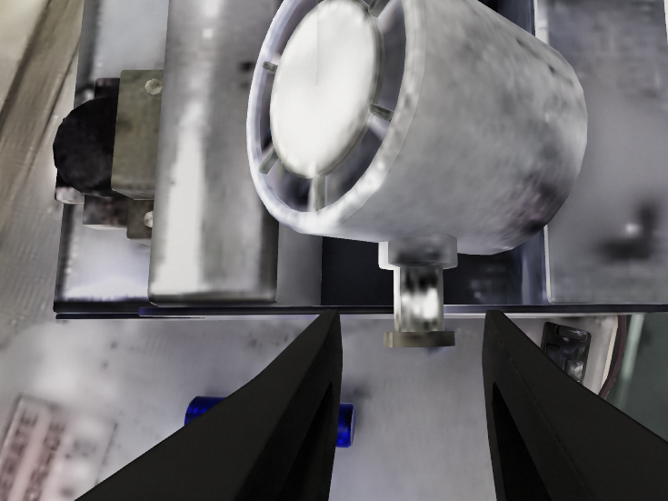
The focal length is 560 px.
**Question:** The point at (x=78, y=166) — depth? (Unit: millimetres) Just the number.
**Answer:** 195

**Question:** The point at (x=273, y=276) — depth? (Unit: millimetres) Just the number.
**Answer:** 130

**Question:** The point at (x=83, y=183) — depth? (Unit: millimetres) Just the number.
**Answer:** 194

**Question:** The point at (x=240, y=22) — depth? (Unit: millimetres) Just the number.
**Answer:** 138

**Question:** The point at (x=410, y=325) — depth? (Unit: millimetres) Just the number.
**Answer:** 111

